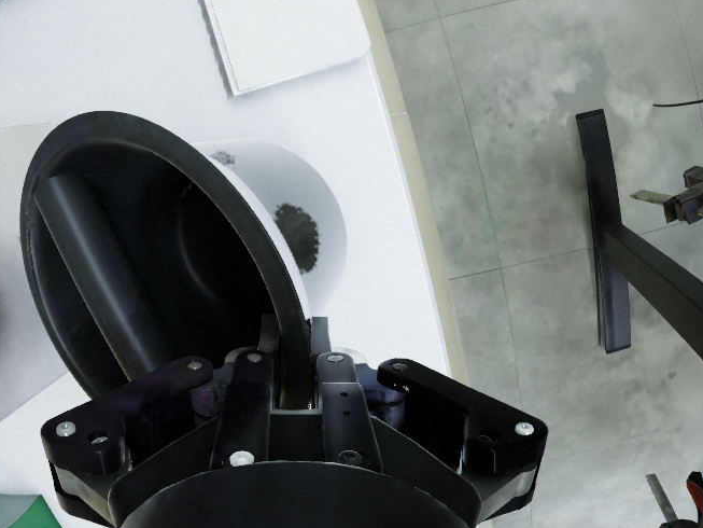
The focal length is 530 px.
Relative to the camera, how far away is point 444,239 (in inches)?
48.11

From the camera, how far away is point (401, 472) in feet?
0.36

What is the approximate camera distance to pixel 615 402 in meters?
1.27

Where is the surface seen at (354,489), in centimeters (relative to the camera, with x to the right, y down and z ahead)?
(0.1, 3.3, 7.2)

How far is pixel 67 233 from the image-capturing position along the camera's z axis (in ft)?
0.71

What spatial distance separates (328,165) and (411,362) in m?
0.22

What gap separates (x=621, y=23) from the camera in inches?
39.95

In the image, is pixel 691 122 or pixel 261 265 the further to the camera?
pixel 691 122

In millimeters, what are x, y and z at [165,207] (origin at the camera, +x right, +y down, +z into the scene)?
(-125, -37, 338)

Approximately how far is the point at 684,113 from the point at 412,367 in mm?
1239

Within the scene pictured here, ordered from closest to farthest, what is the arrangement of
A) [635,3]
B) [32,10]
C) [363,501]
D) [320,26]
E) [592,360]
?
[363,501]
[320,26]
[32,10]
[635,3]
[592,360]

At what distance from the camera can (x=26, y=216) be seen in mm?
223

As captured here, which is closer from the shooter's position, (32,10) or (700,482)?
(32,10)

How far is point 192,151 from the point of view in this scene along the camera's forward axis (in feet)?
0.53

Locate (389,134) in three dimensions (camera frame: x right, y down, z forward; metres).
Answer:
(0.026, -0.085, 0.341)

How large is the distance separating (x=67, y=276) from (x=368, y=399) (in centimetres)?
19.3

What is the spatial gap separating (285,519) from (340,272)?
24.4 centimetres

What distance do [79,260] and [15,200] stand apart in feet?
0.45

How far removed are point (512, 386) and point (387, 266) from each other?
3.489 ft

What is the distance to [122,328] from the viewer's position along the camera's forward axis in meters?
0.23

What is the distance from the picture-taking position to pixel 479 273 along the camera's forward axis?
1232mm

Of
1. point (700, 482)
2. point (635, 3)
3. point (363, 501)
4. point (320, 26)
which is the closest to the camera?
point (363, 501)

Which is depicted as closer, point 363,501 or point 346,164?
point 363,501
